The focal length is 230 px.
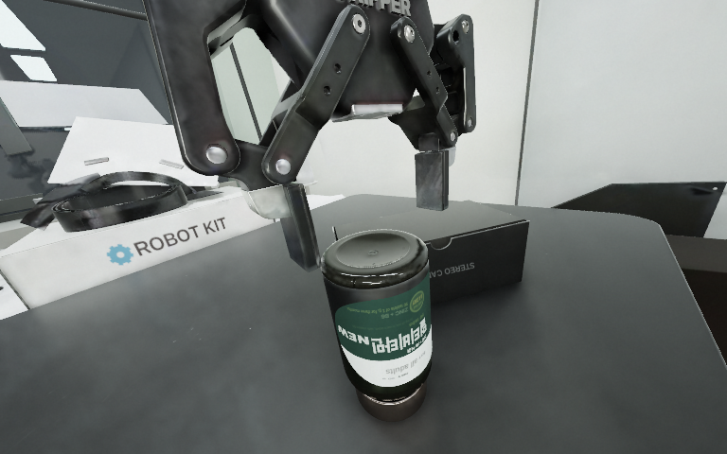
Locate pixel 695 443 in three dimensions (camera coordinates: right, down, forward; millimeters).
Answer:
(180, 118, 124)

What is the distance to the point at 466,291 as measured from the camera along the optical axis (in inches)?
9.88

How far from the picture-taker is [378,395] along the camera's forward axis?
13.6 cm

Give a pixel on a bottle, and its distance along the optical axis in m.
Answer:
[398, 323], 0.116 m

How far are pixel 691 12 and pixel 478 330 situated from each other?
1399mm

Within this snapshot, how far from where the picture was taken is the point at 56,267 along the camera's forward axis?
0.379 m

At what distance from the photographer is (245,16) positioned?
2.79 inches

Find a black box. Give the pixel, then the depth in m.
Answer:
[480,254], 0.238 m

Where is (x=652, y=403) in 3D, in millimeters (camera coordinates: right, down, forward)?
(181, 110, 143)

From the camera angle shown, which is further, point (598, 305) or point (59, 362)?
point (59, 362)

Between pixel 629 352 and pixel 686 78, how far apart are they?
1.307m

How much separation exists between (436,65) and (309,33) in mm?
86

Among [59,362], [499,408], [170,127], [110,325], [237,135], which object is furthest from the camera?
[237,135]

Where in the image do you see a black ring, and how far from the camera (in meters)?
[92, 210], 0.416 meters

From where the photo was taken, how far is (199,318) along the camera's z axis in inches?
11.05

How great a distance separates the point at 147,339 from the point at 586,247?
0.561 metres

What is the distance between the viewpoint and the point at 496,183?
127.3 centimetres

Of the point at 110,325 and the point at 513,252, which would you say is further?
the point at 110,325

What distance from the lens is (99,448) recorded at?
16.0 centimetres

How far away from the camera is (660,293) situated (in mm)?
222
